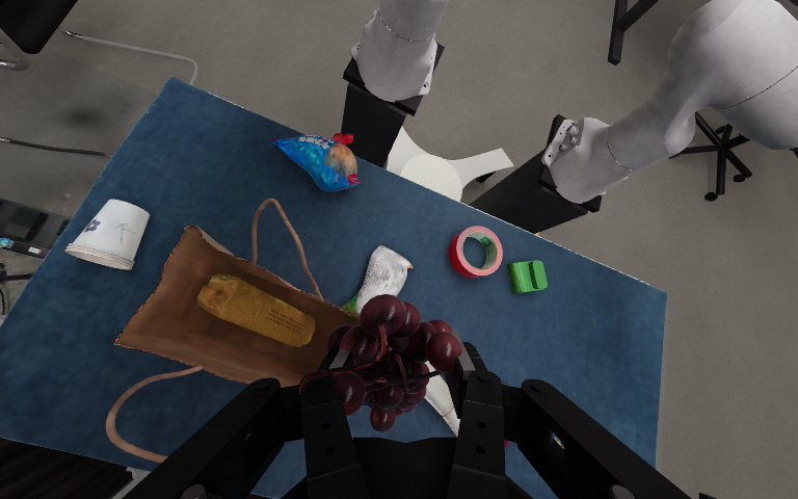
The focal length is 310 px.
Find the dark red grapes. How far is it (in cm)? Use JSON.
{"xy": [393, 391], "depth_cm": 15.9}
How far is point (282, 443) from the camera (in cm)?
11.4
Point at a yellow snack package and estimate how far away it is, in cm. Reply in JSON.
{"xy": [280, 321], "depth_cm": 44.7}
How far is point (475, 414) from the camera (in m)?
0.091
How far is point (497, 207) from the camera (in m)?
0.930
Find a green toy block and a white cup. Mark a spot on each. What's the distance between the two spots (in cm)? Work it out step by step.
Green toy block: at (521, 274), depth ≈ 63.8 cm
White cup: at (124, 237), depth ≈ 44.4 cm
Difference across the image ≈ 65.5 cm
Depth difference = 63.8 − 44.4 = 19.4 cm
Distance = √(difference across the image² + depth difference²) = √(65.5² + 19.4²) = 68.3 cm
